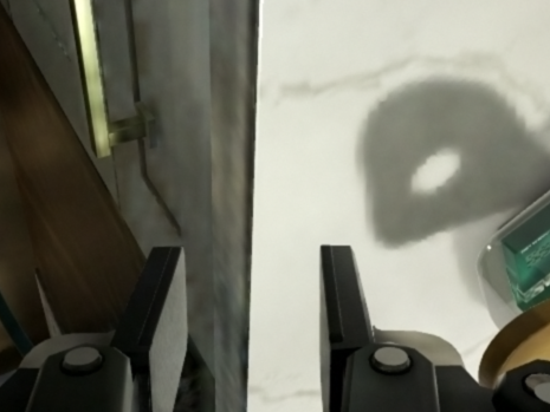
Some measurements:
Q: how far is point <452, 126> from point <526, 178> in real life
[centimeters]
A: Around 6.7 centimeters.
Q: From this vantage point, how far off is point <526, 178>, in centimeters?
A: Approximately 31.5 centimeters.
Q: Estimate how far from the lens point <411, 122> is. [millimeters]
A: 253 millimeters.
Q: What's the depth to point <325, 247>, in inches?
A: Approximately 5.4 inches.
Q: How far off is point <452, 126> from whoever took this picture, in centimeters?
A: Roughly 26.6 centimeters from the viewpoint.
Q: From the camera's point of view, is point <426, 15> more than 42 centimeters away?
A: no
